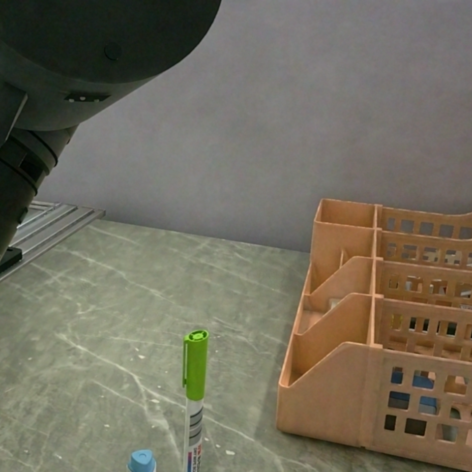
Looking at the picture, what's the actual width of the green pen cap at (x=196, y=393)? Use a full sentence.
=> The width across the green pen cap at (x=196, y=393) works out to 1.4 cm.
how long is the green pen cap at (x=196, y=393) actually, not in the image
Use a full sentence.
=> Physically, the green pen cap at (x=196, y=393) is about 4.1 cm in length.
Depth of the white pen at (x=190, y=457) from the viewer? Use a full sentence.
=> Measured from the camera, the white pen at (x=190, y=457) is 37.1 cm away.
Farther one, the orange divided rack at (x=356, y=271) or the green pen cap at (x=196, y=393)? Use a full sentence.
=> Of the orange divided rack at (x=356, y=271) and the green pen cap at (x=196, y=393), the one farther from the camera is the orange divided rack.
